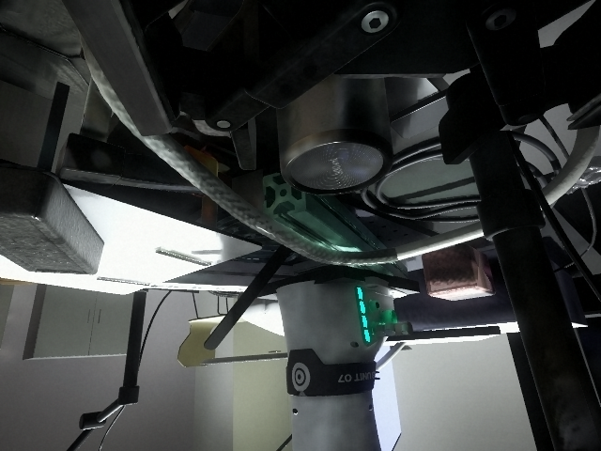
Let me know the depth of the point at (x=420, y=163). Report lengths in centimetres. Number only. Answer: 31.0
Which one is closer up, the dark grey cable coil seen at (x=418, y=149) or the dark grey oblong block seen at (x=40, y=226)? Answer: dark grey oblong block
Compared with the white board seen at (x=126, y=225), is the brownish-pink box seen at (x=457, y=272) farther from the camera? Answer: Yes
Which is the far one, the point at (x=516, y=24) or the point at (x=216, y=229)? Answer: point at (x=216, y=229)
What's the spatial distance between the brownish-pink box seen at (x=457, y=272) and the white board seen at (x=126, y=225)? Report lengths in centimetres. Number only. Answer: 43.9
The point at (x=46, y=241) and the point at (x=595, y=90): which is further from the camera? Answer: point at (x=46, y=241)
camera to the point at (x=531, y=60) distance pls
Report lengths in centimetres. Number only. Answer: 8.1
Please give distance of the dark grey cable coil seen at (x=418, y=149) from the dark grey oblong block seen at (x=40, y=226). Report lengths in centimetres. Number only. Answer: 25.9
